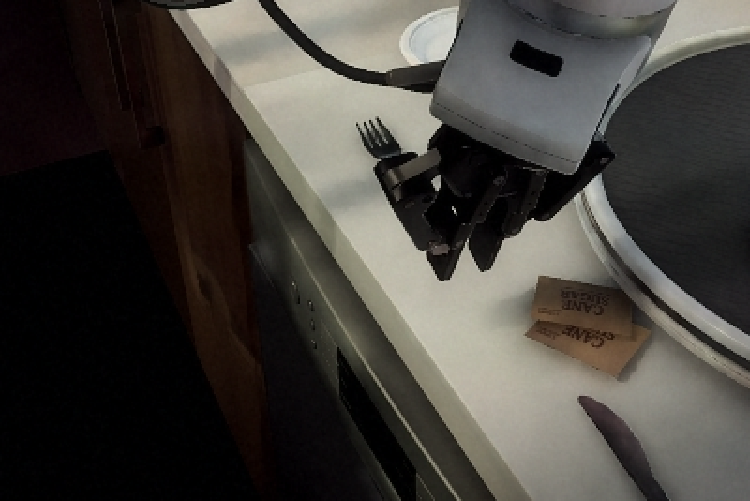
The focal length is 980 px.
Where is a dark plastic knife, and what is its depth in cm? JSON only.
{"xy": [614, 436], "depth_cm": 52.5}
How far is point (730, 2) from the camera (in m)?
0.966
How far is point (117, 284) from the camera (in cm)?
189.1
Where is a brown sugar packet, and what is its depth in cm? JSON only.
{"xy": [559, 293], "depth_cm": 60.9}
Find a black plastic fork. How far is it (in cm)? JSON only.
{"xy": [394, 143], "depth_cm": 75.0}
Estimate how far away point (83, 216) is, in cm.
206.1
